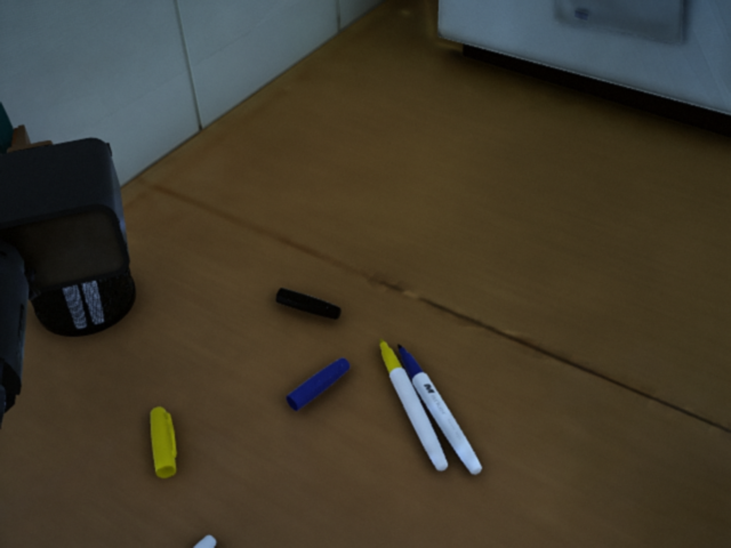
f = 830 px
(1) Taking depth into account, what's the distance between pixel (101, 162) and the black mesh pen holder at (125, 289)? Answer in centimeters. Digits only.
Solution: 22.0
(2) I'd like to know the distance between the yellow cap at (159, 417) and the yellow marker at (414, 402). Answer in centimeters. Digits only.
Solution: 17.7
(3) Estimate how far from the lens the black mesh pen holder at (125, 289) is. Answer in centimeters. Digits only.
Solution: 68.8
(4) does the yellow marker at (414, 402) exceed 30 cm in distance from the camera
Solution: yes
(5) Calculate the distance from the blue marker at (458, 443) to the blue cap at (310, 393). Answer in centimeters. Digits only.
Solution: 11.1
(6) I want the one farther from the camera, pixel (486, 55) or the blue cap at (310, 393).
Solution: pixel (486, 55)
